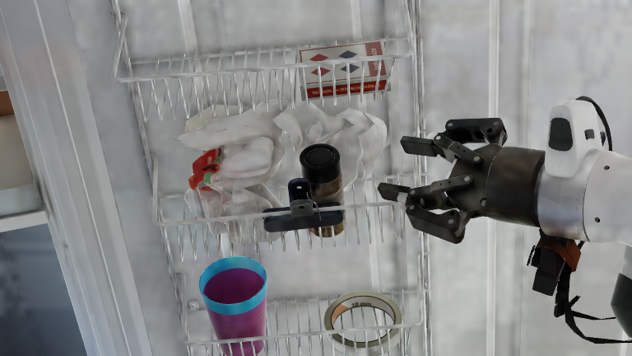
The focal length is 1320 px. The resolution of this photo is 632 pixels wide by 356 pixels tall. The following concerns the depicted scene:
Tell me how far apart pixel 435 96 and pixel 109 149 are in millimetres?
369

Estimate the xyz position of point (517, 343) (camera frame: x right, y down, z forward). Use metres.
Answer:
(0.265, 0.217, 1.738)

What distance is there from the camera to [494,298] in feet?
5.515

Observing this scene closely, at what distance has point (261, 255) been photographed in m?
1.606

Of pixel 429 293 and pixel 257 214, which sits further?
pixel 429 293

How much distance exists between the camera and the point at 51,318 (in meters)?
2.123

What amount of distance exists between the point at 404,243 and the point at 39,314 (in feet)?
2.501

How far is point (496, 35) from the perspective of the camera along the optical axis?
1408 mm

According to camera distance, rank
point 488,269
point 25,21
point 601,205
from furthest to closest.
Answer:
point 488,269
point 25,21
point 601,205

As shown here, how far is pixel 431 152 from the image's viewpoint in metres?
1.359

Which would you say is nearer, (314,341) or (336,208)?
(336,208)

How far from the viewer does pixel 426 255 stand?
160.5 cm

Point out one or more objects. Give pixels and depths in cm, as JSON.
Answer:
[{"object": "purple cup", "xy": [231, 311], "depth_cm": 150.6}, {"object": "black bag clip", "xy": [290, 222], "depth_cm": 139.2}, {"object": "round ring", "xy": [330, 316], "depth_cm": 159.5}]

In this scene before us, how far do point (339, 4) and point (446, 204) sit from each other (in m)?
0.238

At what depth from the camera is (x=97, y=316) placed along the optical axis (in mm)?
1715

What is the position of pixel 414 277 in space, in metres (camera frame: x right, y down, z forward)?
(0.122, 0.123, 1.640)

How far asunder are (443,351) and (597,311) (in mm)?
205

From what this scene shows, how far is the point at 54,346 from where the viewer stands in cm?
216.5
